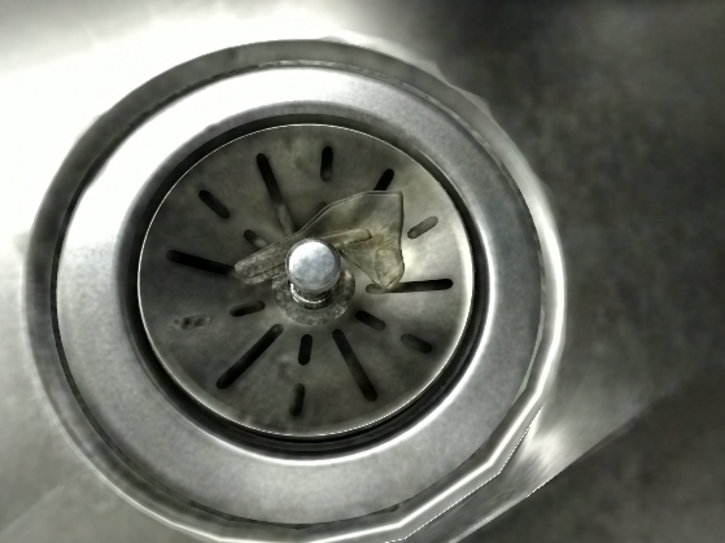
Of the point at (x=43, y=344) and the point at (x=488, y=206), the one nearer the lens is the point at (x=43, y=344).
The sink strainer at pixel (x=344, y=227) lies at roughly 14.7 centimeters from the camera.
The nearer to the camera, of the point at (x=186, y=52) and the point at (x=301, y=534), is the point at (x=301, y=534).
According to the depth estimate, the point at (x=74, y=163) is 12.6 centimeters from the camera.
